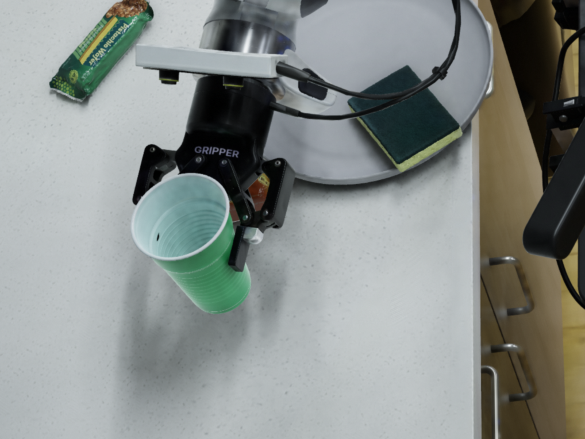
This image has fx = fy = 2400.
The camera is separated from the green candy bar at (131, 20) by 248 centimeters.
In this image, the depth of the silver handle at (496, 422) is roughly 225 centimeters.
The picture puts the green cup at (191, 205) at a depth of 217 centimeters.
The estimated depth of point (283, 240) from the camera is 230 centimeters.
Point (212, 151) is at a depth of 217 centimeters.
The camera depth at point (225, 380) is 222 centimeters.
Along the camera's viewing axis, point (26, 193) is 242 centimeters out.
The picture puts point (469, 254) at a depth of 223 centimeters.
